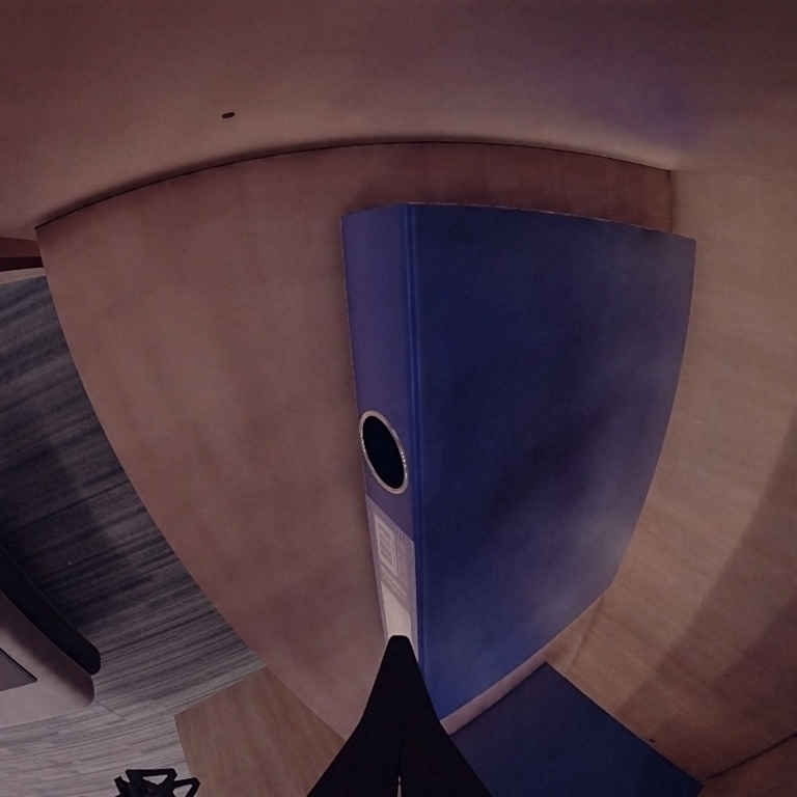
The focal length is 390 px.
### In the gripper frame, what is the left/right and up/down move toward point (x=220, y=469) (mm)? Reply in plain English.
To point right at point (x=220, y=469), I need to shift 61 mm to the left and 31 mm up.

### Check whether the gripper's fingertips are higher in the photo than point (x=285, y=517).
No.

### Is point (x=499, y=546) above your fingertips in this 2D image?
Yes.

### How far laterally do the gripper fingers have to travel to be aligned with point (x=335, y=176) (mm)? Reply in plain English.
The sideways correction needed to align the end effector with point (x=335, y=176) is 20 mm to the left.

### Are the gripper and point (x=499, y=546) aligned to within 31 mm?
no

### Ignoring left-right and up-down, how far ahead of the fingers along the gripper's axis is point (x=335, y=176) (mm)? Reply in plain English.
Looking down the gripper's axis, the fingertips are behind point (x=335, y=176) by 68 mm.

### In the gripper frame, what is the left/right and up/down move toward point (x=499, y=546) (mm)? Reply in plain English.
The in-plane displacement from the gripper axis to point (x=499, y=546) amounts to 44 mm to the right and 22 mm down.

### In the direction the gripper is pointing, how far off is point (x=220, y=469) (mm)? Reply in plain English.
Counting only the direction the gripper points, point (x=220, y=469) is ahead of the jaw tips by 43 mm.

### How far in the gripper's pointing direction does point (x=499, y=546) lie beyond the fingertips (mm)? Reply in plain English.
Along where the gripper points, the separation between its tips and point (x=499, y=546) is 63 mm.

